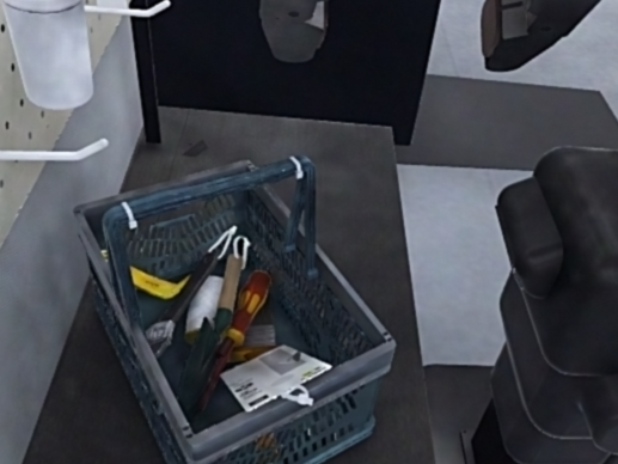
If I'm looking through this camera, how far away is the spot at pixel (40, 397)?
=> 26.0 inches
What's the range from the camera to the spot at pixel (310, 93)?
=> 84.5 inches
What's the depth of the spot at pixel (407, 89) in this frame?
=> 83.6 inches
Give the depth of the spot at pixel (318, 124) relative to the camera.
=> 42.3 inches
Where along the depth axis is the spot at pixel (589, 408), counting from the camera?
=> 27.3 inches
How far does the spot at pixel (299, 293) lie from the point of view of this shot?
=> 27.6 inches
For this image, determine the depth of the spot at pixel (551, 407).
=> 30.5 inches
